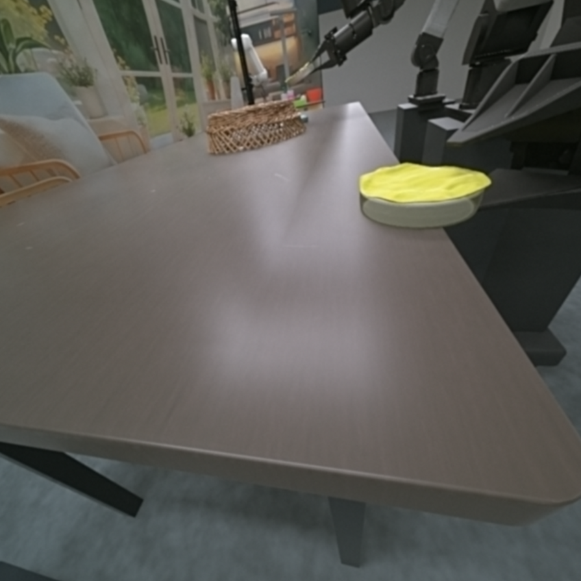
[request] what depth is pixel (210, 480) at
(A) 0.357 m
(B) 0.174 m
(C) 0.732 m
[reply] (C)
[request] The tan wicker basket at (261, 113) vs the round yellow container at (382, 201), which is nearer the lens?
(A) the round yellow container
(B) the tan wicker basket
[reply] (A)
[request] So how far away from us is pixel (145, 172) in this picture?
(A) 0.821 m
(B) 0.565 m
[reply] (B)
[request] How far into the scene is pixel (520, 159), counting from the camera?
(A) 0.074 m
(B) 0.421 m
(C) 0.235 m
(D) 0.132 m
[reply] (C)
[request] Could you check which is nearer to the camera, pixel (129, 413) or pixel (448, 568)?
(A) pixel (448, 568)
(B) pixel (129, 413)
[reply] (B)
